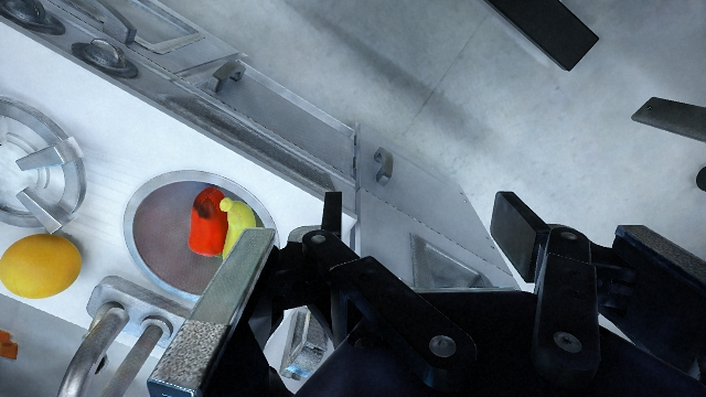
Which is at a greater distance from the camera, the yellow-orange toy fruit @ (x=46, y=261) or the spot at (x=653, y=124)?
yellow-orange toy fruit @ (x=46, y=261)
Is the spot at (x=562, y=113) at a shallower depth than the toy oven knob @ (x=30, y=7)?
nope
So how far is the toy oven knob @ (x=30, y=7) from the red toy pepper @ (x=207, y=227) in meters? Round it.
0.26
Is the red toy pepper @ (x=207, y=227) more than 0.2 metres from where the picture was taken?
yep
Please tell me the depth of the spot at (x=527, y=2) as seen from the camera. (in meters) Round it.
0.65
